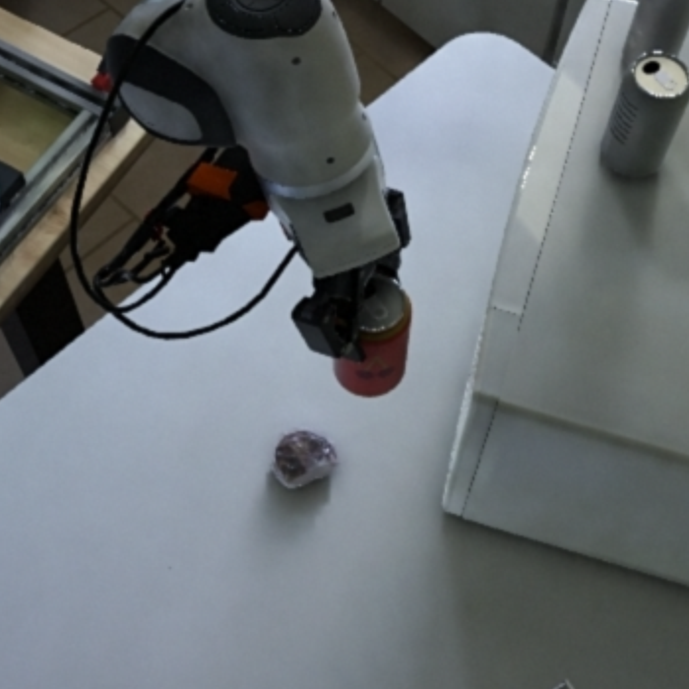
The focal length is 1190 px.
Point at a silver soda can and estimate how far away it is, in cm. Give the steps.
Pixel: (668, 83)
Edges: (625, 174), (669, 53)
Size in pixels = √((669 − 625)² + (174 − 53)²) = 129 px
Real size ≈ 12.7 cm
Depth = focal length × real size ÷ size in pixels = 1190 × 12.7 ÷ 129 = 117.2 cm
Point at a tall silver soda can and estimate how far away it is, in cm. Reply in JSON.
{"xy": [654, 10], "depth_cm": 117.2}
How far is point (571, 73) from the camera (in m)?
1.250
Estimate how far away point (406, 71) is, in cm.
260.4
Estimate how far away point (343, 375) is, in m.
1.034
